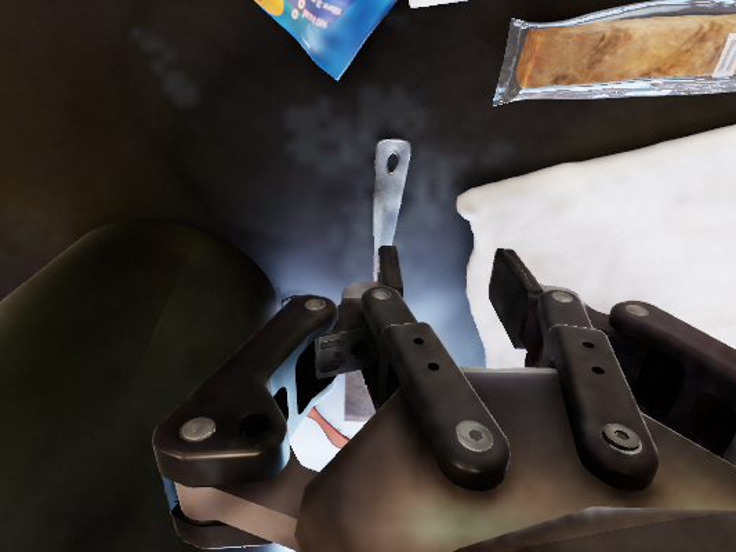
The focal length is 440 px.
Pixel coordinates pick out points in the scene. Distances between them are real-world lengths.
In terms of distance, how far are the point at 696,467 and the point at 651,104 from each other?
234 mm

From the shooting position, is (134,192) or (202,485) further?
(134,192)

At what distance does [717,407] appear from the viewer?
0.362 ft

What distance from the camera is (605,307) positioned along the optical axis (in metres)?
0.350

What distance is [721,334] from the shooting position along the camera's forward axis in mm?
376

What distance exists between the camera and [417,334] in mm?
99

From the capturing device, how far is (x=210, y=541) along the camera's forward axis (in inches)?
3.31

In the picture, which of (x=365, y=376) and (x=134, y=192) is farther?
(x=134, y=192)

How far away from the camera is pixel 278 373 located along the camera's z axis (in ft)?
0.319

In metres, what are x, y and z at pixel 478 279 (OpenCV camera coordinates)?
(0.081, 0.003, 0.321)

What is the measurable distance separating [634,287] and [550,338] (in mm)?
281

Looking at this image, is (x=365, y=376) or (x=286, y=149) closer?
(x=365, y=376)

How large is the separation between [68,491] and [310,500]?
0.142 meters

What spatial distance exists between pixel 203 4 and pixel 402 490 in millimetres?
233

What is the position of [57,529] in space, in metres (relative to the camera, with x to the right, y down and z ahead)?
(-0.107, 0.087, 0.152)

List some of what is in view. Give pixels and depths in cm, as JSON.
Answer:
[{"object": "metal spatula", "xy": [384, 233], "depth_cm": 31.2}]

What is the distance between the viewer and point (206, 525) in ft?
0.270

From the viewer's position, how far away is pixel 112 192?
29.3cm
